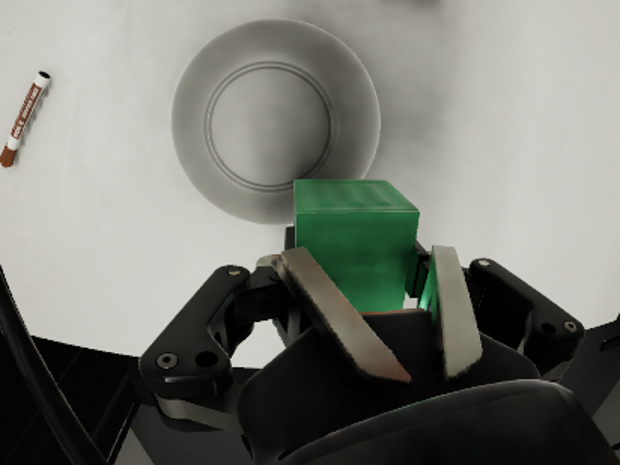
Checking: how far is the spot at [569, 184] from my camera right now?
(A) 0.14 meters
(B) 0.29 meters
(C) 0.61 meters
(B)

Checking: how far is the spot at [379, 270] from my camera right now?
(A) 0.09 meters
(B) 0.04 meters
(C) 0.15 meters
(D) 0.06 meters
(C)

Checking: how far is the spot at [191, 271] from my camera right now?
(A) 0.32 meters
(B) 0.73 meters
(C) 0.48 meters
(A)

Checking: how far is the grey bowl @ [315, 124] from my camera right now?
(A) 0.12 meters
(B) 0.20 meters
(B)

